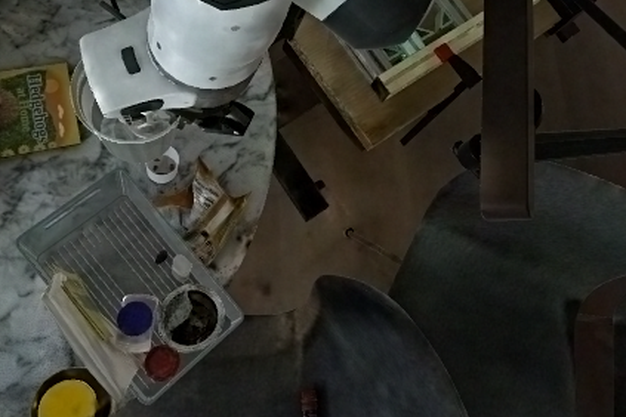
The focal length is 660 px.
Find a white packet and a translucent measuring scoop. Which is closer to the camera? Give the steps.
White packet: pixel (83, 340), depth: about 68.1 cm
Translucent measuring scoop: pixel (172, 153), depth: about 96.4 cm
Depths: 68.1 < 96.4
Answer: white packet
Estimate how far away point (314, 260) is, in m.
1.74
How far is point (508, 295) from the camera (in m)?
1.38
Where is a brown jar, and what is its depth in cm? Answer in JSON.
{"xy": [82, 413], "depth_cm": 70.4}
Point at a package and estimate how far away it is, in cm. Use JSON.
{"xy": [76, 284], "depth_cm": 83.9}
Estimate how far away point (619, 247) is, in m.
1.23
